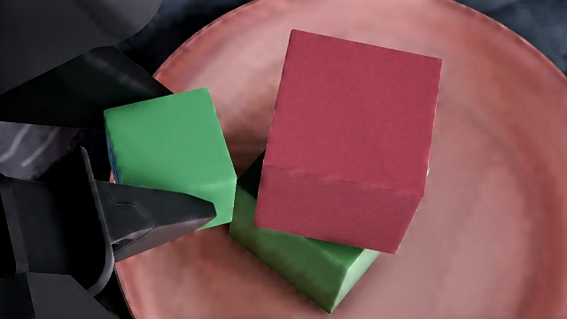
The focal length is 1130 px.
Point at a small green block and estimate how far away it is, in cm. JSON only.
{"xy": [170, 150], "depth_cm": 29.4}
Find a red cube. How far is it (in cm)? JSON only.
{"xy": [333, 144], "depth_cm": 34.5}
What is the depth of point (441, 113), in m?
0.47
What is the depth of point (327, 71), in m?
0.36
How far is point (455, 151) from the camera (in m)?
0.46
